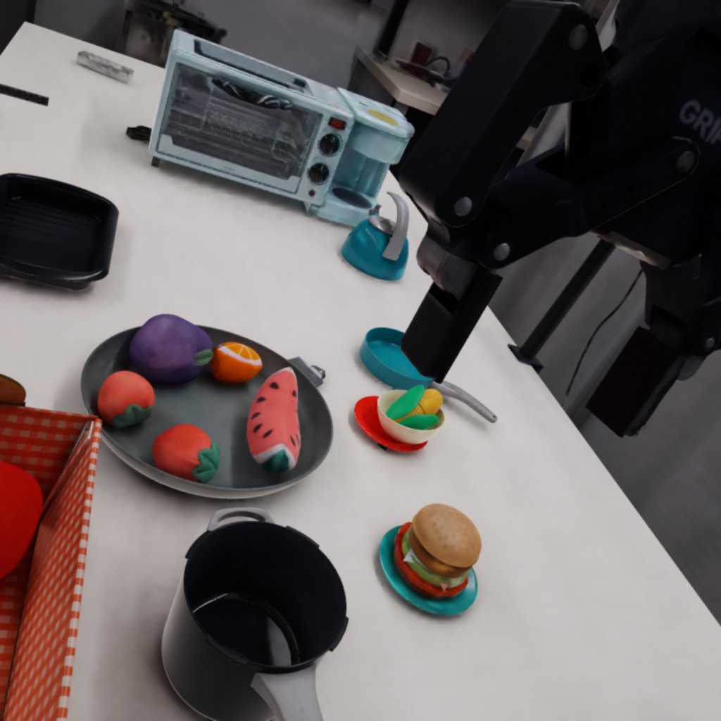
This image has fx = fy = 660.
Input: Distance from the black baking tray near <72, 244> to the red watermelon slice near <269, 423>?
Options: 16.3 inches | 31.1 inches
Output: 16.3 inches
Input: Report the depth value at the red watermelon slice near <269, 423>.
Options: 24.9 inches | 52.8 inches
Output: 24.9 inches
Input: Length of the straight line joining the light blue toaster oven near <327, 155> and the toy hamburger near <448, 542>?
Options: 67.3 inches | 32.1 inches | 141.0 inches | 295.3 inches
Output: 32.1 inches
